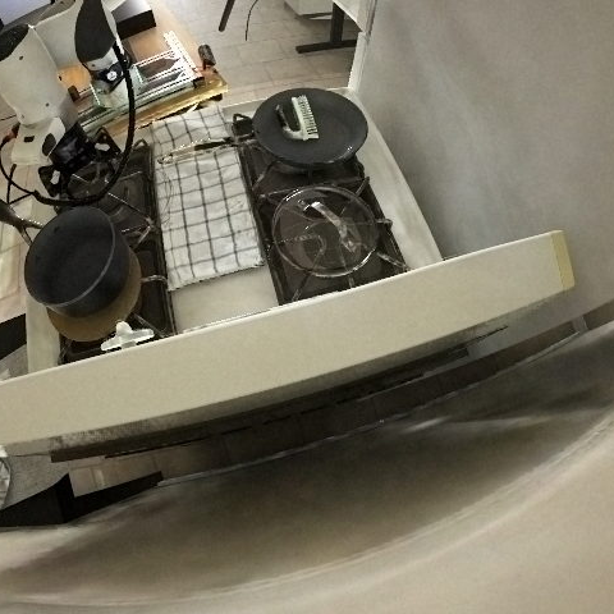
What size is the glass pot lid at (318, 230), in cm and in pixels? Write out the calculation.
True span ≈ 17.0 cm
Edge pixels: (271, 230), (378, 230)
Span in the image = 378 - 271 = 107 px
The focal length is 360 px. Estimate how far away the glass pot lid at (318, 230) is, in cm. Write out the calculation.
Distance from the camera = focal length * true span / span in the image = 360 * 17.0 / 107 = 57.2 cm
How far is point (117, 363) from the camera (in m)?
0.27
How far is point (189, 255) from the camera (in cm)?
58.8
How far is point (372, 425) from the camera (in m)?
1.29
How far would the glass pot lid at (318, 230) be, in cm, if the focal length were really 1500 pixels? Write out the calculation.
Distance from the camera = focal length * true span / span in the image = 1500 * 17.0 / 107 = 238.3 cm
